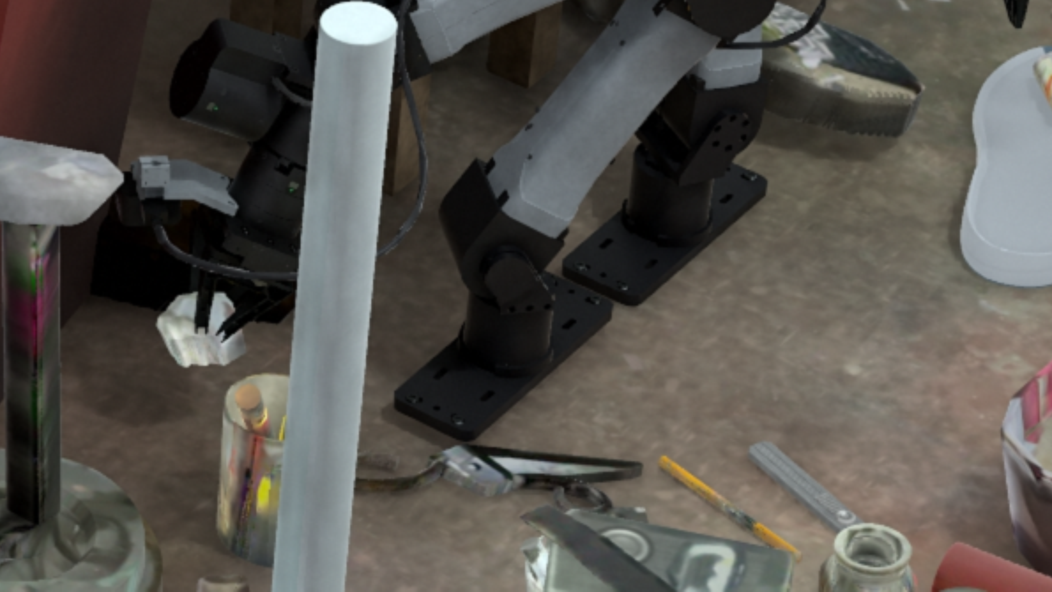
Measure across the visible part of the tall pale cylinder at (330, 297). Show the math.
Actual size ≈ 4.0 cm
Opposite edges: (297, 294), (370, 301)
Apparent size = sqrt((370 - 297)^2 + (301 - 294)^2) = 73 px
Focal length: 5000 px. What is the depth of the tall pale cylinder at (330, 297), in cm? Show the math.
Depth = focal length * actual size / apparent size = 5000 * 4.0 / 73 = 274.0 cm
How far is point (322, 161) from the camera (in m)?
2.631
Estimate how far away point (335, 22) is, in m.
2.598
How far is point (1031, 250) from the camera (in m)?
3.786
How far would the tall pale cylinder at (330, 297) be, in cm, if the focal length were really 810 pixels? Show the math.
Depth = focal length * actual size / apparent size = 810 * 4.0 / 73 = 44.4 cm
